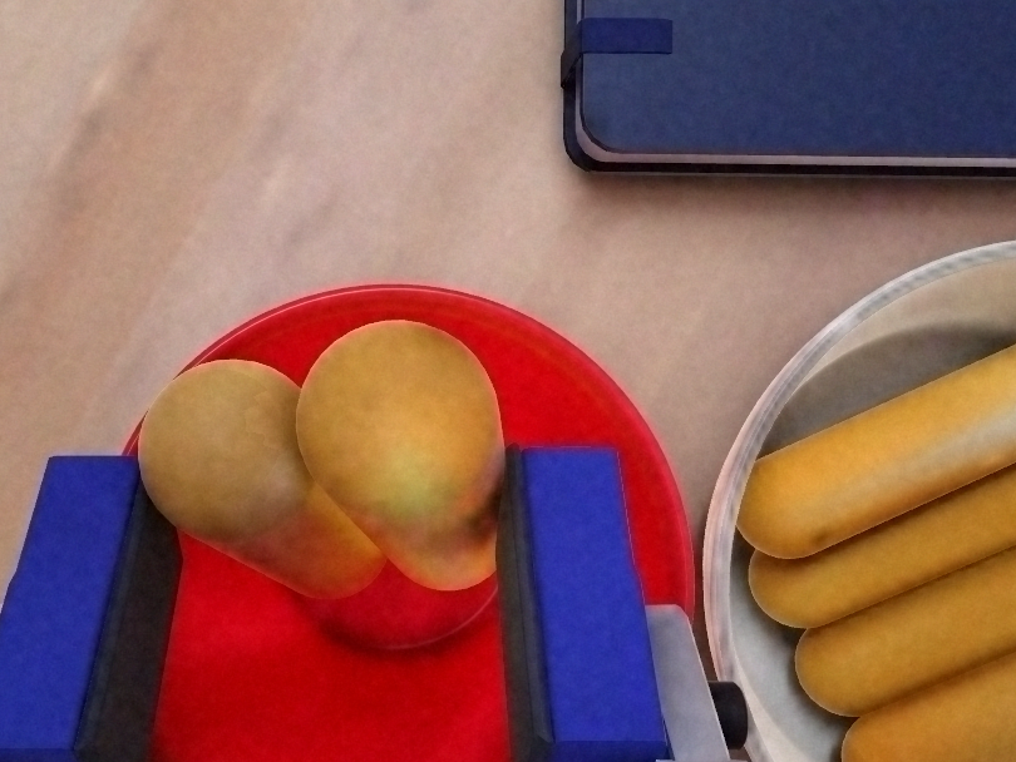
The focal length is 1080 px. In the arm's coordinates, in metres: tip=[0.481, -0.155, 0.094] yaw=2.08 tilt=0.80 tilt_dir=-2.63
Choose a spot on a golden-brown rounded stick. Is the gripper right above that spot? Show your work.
Golden-brown rounded stick: pixel (996, 422)
Spot straight below the gripper: (355, 483)
Gap right in the picture: about 0.109 m
Gap up in the picture: about 0.009 m
Picture right, in the arm's axes = (cos(yaw), sin(yaw)) = (cos(2.08), sin(2.08)) = (-0.487, 0.873)
Picture up, in the arm's axes = (-sin(yaw), cos(yaw)) = (-0.873, -0.487)
Move = gap right * picture right + gap up * picture up = 0.109 * (-0.487, 0.873) + 0.009 * (-0.873, -0.487) = (-0.061, 0.091) m
New position = tip + move = (0.481, -0.155) + (-0.061, 0.091) = (0.420, -0.064) m
Length of the move = sqrt((-0.061)^2 + 0.091^2) = 0.110 m
Lined up (within 0.02 m)? 0.110 >= 0.02, so no
